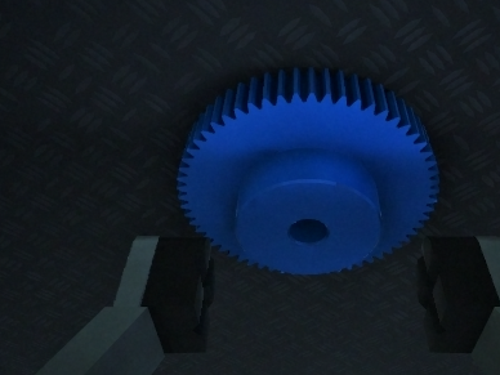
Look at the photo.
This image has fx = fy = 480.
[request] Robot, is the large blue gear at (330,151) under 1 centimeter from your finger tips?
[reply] no
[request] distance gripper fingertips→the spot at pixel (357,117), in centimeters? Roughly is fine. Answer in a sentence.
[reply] The spot at pixel (357,117) sits 3 centimeters from the gripper's fingertips.
